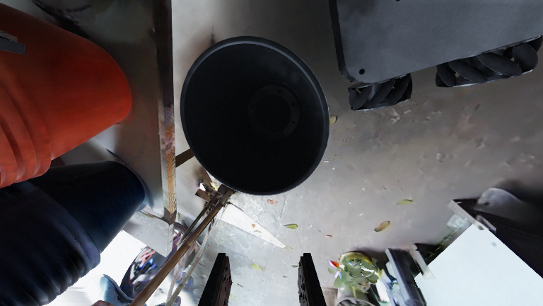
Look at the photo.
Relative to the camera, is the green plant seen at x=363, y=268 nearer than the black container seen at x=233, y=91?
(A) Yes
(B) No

(B) No

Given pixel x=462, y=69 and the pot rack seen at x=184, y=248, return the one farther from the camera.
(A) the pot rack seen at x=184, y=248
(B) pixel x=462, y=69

(A) the pot rack seen at x=184, y=248

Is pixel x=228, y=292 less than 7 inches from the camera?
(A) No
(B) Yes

(B) Yes

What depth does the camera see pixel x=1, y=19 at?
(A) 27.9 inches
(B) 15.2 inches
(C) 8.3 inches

(C) 8.3 inches

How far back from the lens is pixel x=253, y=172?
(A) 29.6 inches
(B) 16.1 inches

(B) 16.1 inches

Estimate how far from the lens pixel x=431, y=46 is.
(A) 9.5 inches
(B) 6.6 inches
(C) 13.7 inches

(C) 13.7 inches

